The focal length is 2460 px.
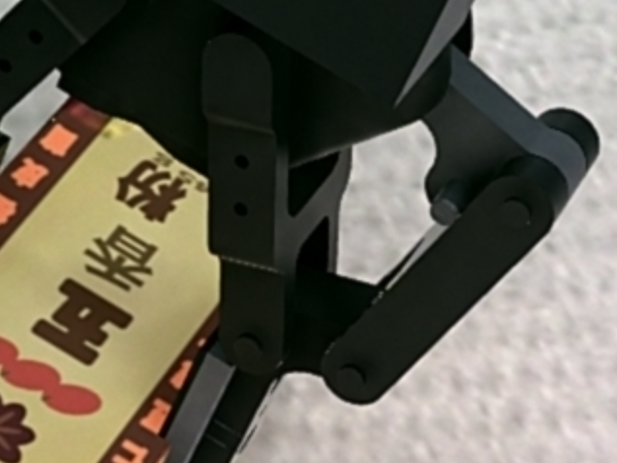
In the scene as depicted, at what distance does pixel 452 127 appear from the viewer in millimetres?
391

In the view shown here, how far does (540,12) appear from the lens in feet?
1.992

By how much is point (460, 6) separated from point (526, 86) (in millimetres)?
281

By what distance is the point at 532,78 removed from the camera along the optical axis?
1.938ft

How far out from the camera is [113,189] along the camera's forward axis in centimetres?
47.2

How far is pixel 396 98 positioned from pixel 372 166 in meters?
0.255

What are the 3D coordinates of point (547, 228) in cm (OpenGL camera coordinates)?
(3.7, 0.0, -38.4)

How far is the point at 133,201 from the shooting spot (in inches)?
18.56

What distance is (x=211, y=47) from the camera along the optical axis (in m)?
0.383

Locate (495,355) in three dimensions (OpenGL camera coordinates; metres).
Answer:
(0.040, -0.027, -0.530)

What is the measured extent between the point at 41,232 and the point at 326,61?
0.165 m

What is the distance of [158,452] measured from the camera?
43.8 cm

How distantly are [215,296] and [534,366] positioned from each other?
96 mm

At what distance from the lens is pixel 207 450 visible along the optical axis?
0.442 metres

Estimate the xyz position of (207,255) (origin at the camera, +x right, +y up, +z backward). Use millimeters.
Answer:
(-19, -5, -468)

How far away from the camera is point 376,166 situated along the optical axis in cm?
55.9
